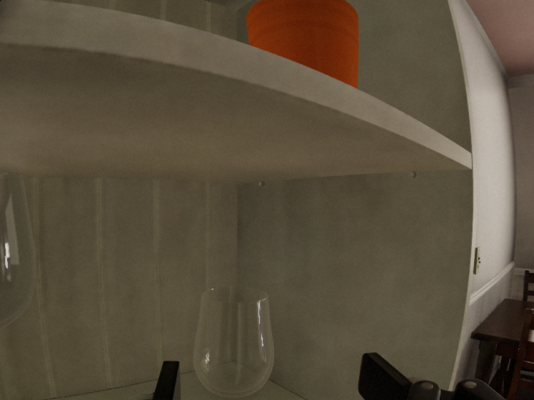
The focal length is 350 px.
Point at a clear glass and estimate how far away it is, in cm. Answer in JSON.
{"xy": [222, 336], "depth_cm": 33.0}
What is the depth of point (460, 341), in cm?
20.7
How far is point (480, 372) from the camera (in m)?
1.282
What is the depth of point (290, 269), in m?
0.358
